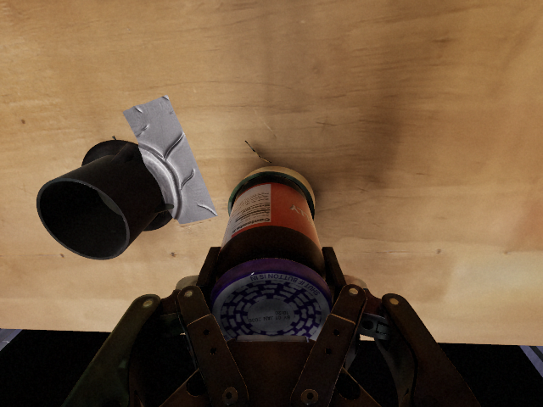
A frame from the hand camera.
Operator: Say how far the tool tip is from the black holder at (120, 202). (Unit: mm)
Robot: Right now, the black holder at (120, 202) is 127 mm from the gripper tips.
Operator: Aligning with the tape roll at (310, 194). Lateral correction? Vertical correction in mm?
Robot: Along its own axes, the gripper should go toward the tape roll at (310, 194) by 35 mm to the right and 20 mm up.
Operator: What forward distance along the gripper's pointing direction separates the fingertips from the tape roll at (310, 194) in mm?
Robot: Along the tool axis, the tape roll at (310, 194) sits beyond the tool tip by 56 mm.
